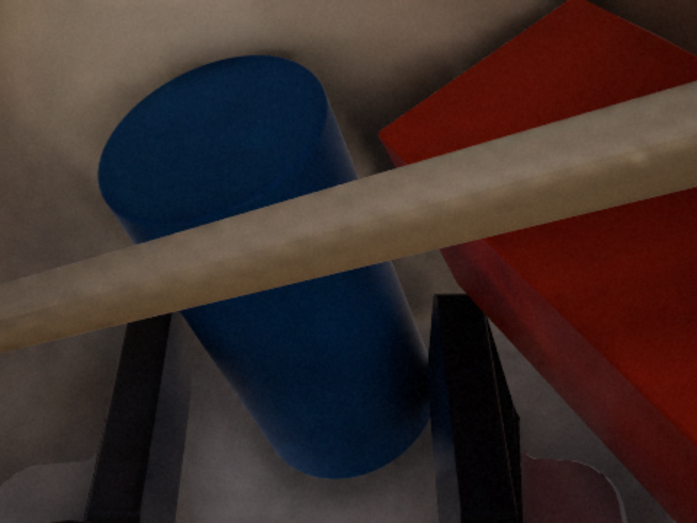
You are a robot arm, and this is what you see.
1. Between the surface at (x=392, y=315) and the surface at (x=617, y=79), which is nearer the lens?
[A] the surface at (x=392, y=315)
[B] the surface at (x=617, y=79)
B
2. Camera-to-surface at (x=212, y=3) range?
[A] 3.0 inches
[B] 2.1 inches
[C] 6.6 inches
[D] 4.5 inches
D
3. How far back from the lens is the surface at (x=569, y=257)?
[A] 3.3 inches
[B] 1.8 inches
A
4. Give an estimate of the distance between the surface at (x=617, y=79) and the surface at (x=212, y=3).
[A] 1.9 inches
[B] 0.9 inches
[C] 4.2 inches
A
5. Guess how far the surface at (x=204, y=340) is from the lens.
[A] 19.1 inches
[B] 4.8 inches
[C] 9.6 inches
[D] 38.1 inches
B
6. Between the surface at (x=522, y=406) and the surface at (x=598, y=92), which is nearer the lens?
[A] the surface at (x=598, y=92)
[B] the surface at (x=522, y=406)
A
